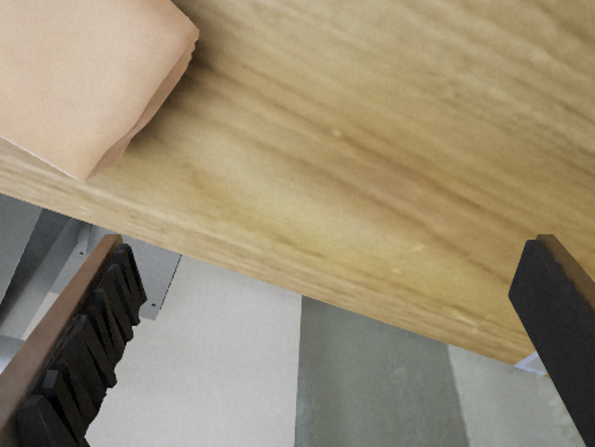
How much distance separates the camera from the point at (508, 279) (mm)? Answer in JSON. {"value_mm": 195}
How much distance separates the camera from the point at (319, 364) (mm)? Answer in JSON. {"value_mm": 1062}
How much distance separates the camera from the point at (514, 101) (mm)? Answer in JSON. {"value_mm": 139}
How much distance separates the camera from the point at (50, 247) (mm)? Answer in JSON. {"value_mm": 666}
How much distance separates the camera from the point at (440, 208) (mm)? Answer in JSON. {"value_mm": 170}
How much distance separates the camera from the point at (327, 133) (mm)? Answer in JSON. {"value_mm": 151}
